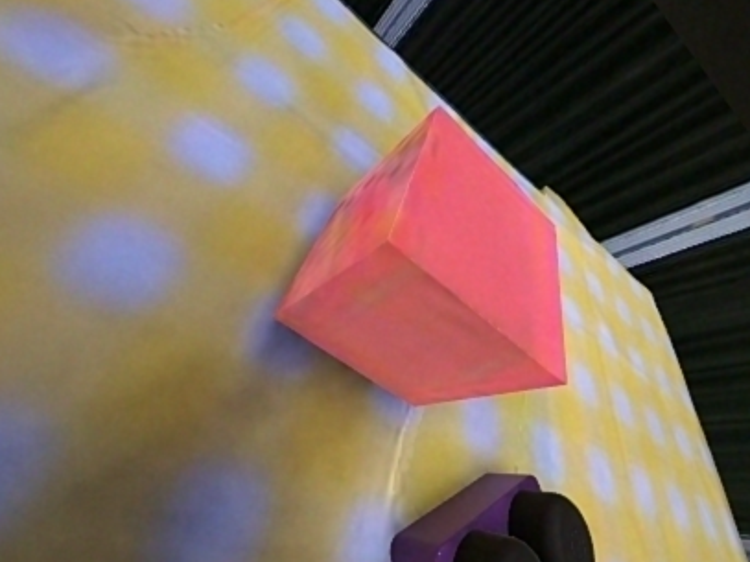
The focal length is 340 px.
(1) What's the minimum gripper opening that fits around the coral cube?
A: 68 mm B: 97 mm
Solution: B: 97 mm
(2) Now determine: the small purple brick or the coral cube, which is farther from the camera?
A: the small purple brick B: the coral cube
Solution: A: the small purple brick
